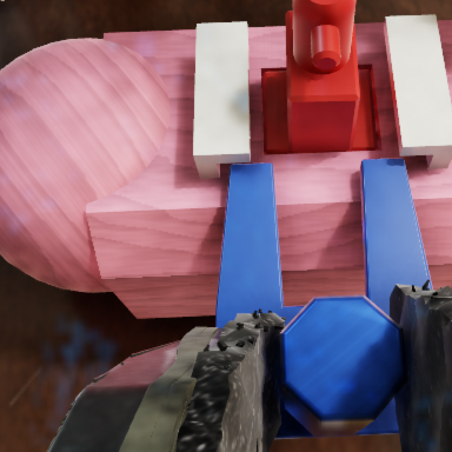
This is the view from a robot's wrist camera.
Compute the lateral displacement of the red block from the center of the fingertips. In cm, please.
Answer: 0.2 left
how far is the red block off the gripper line vertically in the hand cam
In cm, please.
Answer: 2.9 up
Along the approach vector, what's the offset from the TCP to the red block? In cm, please. Just the number.
Answer: 1.6
